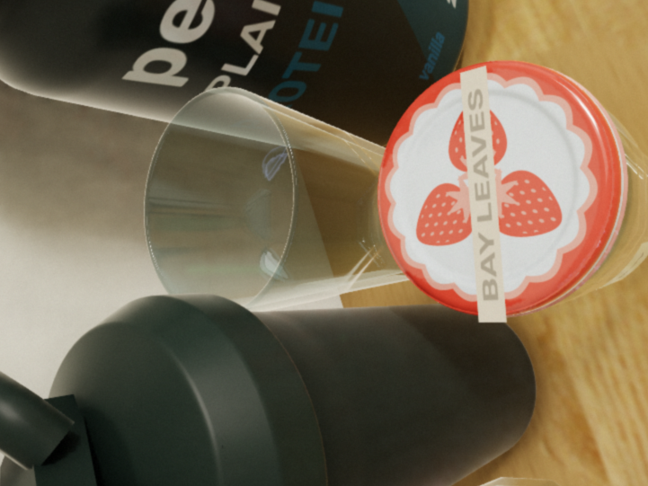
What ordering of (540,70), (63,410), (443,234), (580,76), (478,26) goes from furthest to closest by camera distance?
(478,26) > (580,76) > (443,234) > (540,70) > (63,410)

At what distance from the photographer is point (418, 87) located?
0.955ft

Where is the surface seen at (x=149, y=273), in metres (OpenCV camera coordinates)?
(-0.073, 0.013, 0.267)

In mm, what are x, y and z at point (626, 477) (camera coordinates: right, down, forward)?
(122, 95, 257)

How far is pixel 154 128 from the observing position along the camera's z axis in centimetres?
30.3

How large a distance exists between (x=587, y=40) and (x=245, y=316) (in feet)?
0.656

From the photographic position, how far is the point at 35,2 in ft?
0.593

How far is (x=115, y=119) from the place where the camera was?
0.287 metres

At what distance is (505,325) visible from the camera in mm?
283

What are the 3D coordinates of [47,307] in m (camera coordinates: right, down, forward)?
(-0.099, 0.023, 0.229)

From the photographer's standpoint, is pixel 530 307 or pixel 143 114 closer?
pixel 530 307

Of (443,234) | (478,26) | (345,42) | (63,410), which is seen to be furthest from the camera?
(478,26)

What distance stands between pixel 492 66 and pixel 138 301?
5.03 inches

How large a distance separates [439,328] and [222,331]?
110 millimetres

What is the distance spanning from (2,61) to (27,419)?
124 mm

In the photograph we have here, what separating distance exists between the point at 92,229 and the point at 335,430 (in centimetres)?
14.2

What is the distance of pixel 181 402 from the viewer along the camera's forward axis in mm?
144

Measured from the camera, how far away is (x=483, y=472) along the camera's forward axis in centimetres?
29.7

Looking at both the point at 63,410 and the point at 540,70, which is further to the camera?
the point at 540,70

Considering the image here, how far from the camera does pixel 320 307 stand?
0.339 m

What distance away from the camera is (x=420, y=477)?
202 millimetres

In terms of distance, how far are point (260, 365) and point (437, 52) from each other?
7.44 inches

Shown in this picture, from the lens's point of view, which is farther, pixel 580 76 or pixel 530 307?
pixel 580 76
